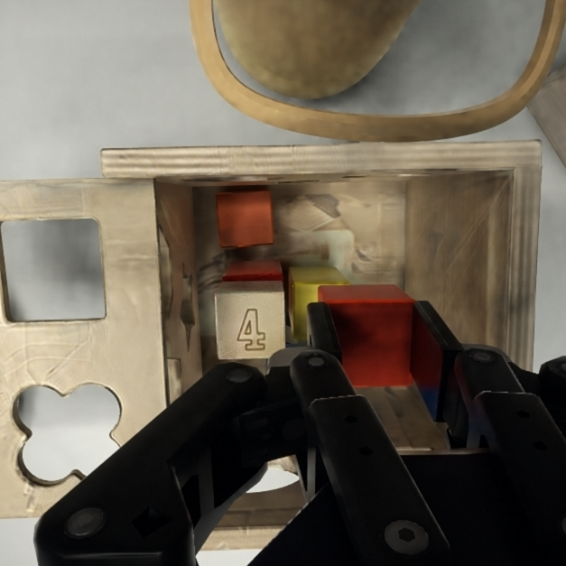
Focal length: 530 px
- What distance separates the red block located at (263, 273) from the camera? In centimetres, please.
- about 25.3 centimetres
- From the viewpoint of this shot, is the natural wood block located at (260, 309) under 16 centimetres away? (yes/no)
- no
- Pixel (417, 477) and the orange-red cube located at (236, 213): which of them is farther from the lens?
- the orange-red cube located at (236, 213)
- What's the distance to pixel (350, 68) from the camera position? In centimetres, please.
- about 24.1 centimetres
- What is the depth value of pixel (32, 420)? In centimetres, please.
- about 32.3 centimetres
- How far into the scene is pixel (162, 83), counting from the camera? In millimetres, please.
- about 294 millimetres
